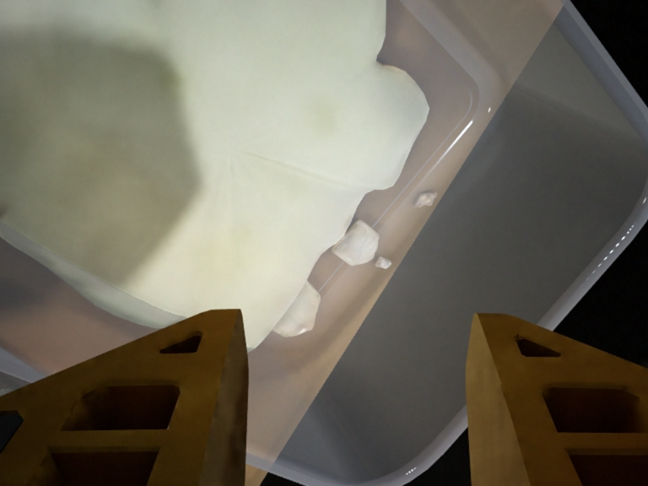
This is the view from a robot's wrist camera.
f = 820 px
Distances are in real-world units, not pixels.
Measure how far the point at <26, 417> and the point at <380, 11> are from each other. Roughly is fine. approximately 15cm
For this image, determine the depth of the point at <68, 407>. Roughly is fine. approximately 9cm
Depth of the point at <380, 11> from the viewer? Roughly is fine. approximately 21cm
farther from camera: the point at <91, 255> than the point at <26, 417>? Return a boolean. true
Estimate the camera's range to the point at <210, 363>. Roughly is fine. approximately 9cm
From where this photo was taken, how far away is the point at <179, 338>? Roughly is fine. approximately 10cm
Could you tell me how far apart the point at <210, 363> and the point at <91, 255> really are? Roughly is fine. approximately 11cm
